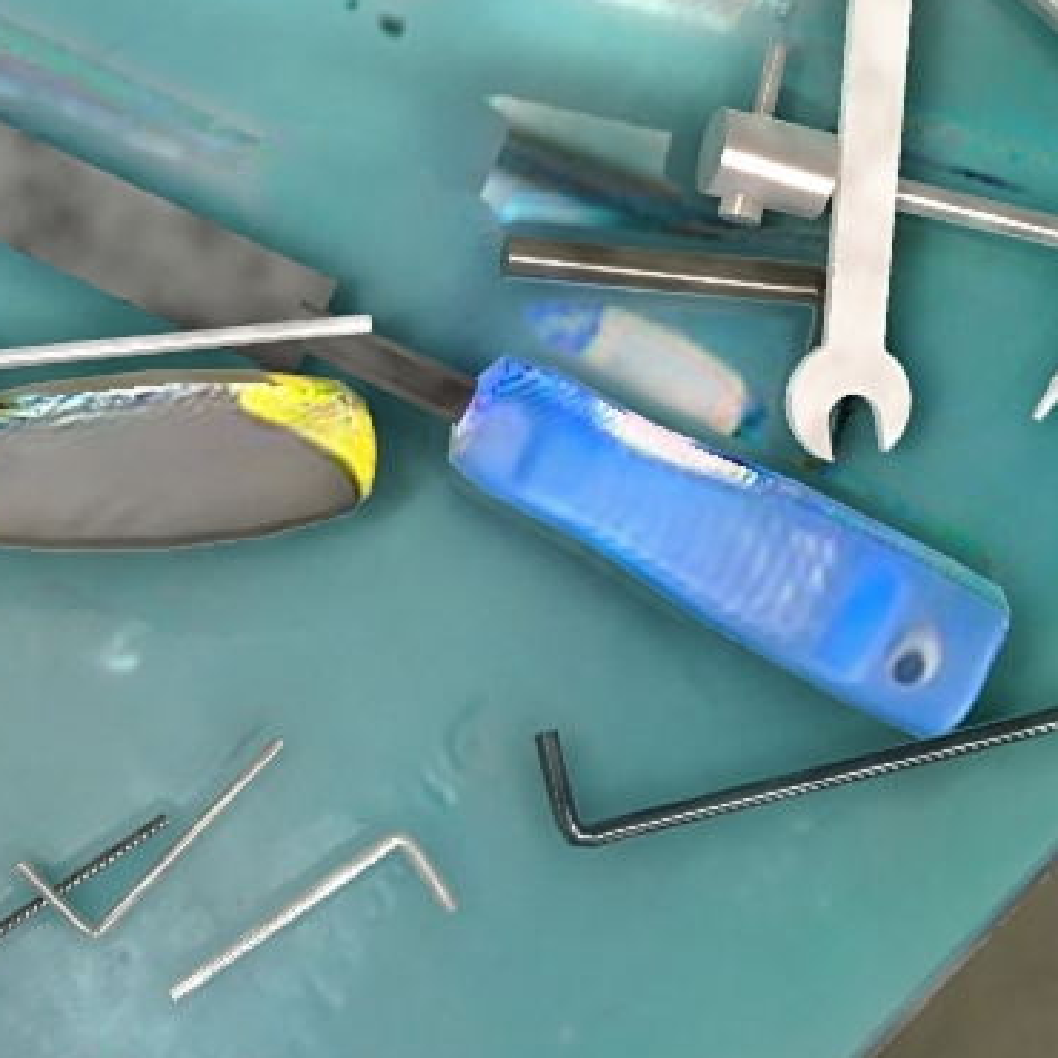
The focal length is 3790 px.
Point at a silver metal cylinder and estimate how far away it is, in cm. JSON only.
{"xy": [744, 164], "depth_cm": 67.5}
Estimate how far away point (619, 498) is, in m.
0.669
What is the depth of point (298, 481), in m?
0.651
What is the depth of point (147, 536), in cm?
65.4
